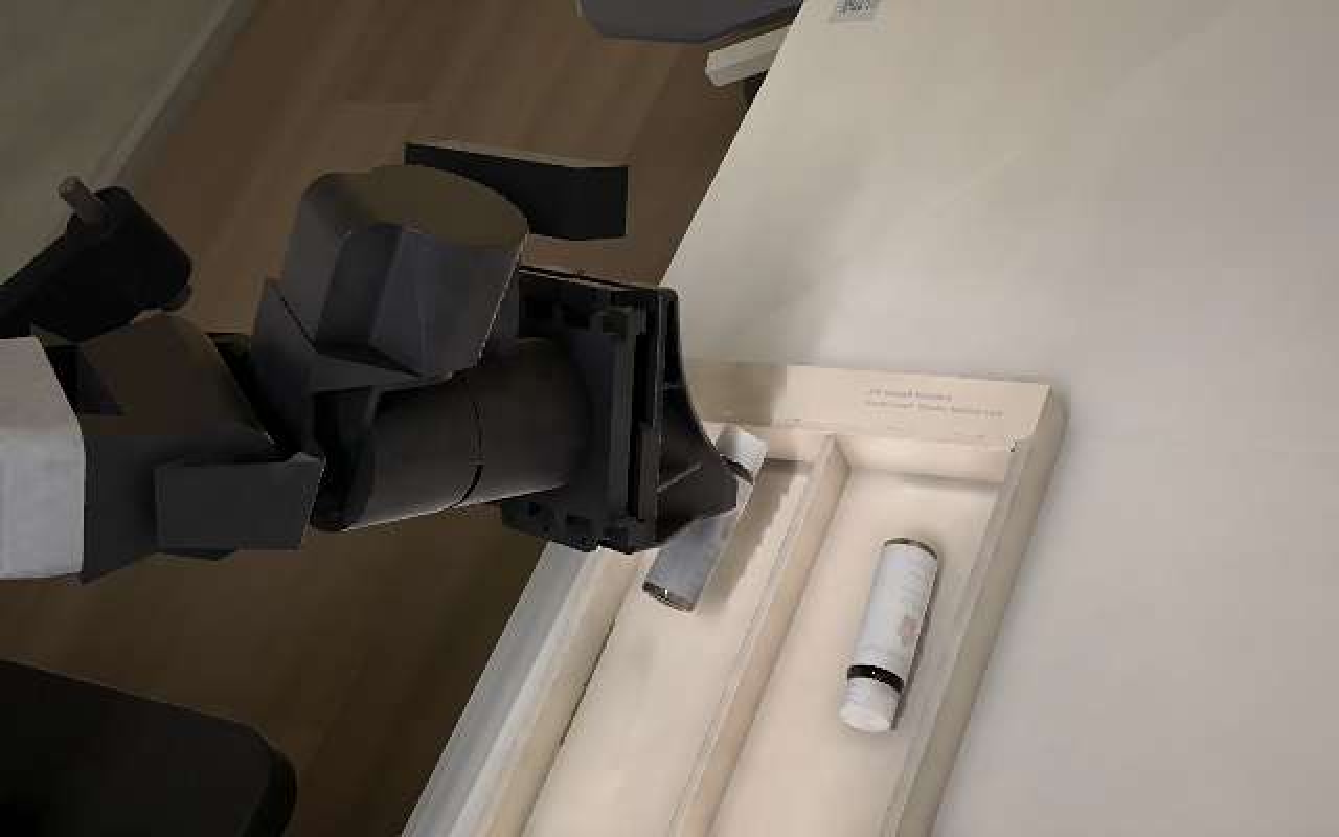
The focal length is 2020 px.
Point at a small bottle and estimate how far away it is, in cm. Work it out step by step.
Location: (883, 609)
Edge pixels: (866, 605), (922, 621)
Apparent size = √((922 - 866)² + (621 - 605)²) = 58 px
Real size ≈ 2.3 cm
Distance from the camera = focal length · real size / apparent size = 2020 · 2.3 / 58 = 80.1 cm
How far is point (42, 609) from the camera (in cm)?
219.0
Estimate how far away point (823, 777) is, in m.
0.804
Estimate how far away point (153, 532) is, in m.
0.638
